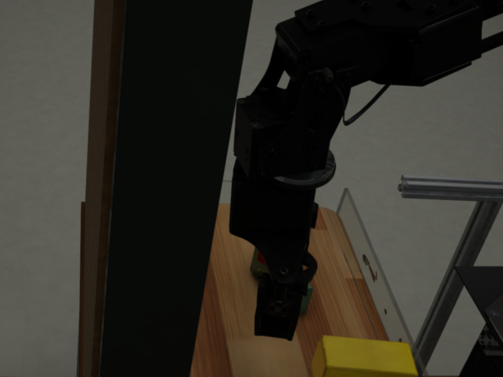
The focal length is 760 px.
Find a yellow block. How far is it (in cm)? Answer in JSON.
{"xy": [388, 368], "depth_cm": 48.0}
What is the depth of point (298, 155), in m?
0.39
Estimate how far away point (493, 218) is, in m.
0.91
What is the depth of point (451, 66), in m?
0.36
